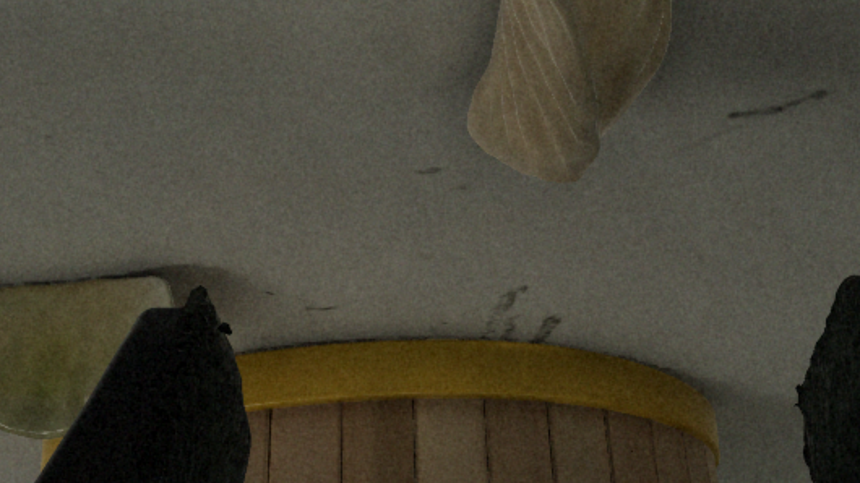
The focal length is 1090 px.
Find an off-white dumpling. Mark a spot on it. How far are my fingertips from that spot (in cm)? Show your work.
Where the fingertips would meet: at (527, 359), depth: about 10.5 cm
Off-white dumpling: at (557, 78), depth: about 13.4 cm
Forward = object depth - fingertip depth = 13.4 - 10.5 = 2.9 cm
Right of the fingertips: about 0.6 cm
Down from the fingertips: about -3.1 cm
Straight-line distance = sqrt(forward^2 + right^2 + down^2) = sqrt(2.9^2 + 0.6^2 + (-3.1)^2) = 4.3 cm
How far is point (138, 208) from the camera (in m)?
0.210
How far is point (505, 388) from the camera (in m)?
0.277
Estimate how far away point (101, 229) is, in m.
0.217
